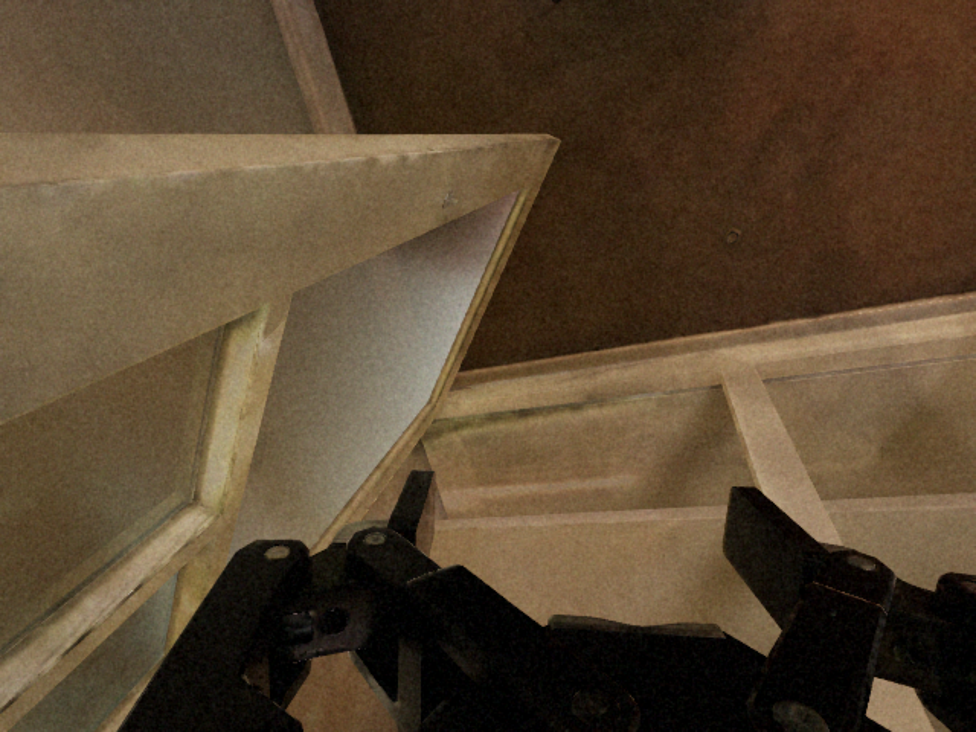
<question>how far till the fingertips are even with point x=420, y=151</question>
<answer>11.9 centimeters</answer>
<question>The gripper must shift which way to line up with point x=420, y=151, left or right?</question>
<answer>left</answer>
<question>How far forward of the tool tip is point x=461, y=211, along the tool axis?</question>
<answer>24.7 centimeters</answer>
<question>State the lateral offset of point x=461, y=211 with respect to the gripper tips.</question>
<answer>5.2 centimeters to the left</answer>
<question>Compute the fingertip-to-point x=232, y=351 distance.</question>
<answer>13.6 centimeters</answer>
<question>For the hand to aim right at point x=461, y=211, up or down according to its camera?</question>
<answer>up</answer>
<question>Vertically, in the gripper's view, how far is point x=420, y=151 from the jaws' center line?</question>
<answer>12.6 centimeters up</answer>
